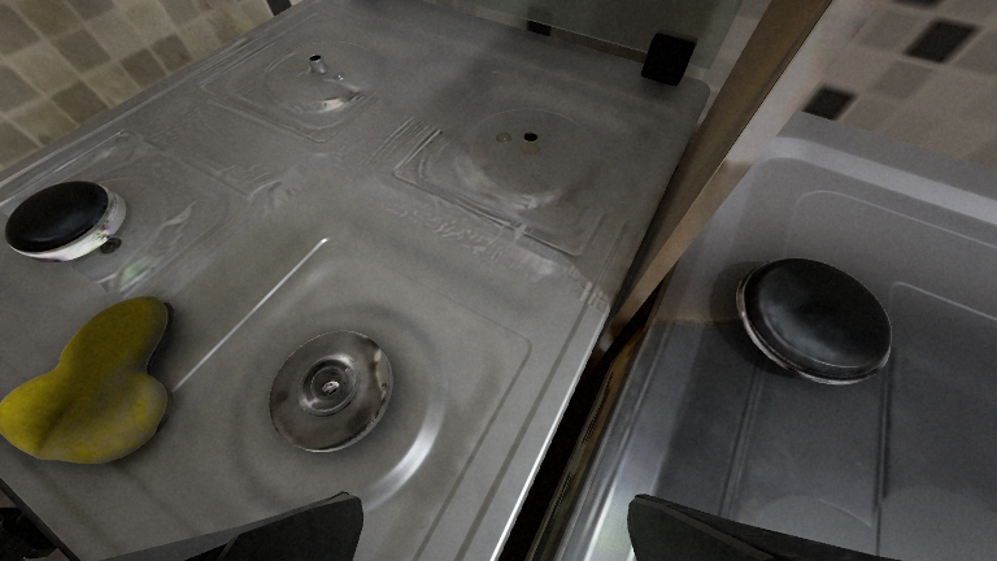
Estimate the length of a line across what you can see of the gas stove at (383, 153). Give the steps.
Real size ≈ 56.7 cm
Edge pixels: (53, 142), (677, 164)
Size in the image = √((677 - 53)² + (164 - 142)²) = 624 px
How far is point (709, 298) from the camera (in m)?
0.271
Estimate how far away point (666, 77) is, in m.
0.379
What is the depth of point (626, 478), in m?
0.208
